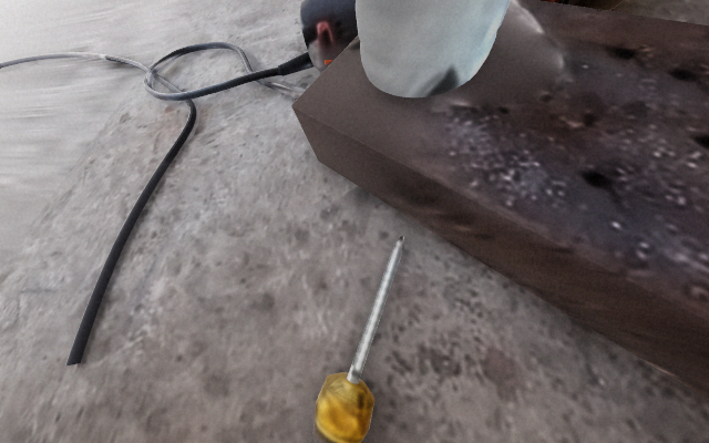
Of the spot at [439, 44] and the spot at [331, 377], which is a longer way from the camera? The spot at [331, 377]
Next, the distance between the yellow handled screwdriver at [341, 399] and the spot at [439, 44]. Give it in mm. About 163mm
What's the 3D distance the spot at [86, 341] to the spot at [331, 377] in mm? About 197mm
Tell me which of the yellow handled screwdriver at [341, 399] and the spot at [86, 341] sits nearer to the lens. The yellow handled screwdriver at [341, 399]
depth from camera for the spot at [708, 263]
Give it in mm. About 69mm
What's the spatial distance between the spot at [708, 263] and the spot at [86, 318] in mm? About 342mm
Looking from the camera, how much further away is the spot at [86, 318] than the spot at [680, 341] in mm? About 80mm
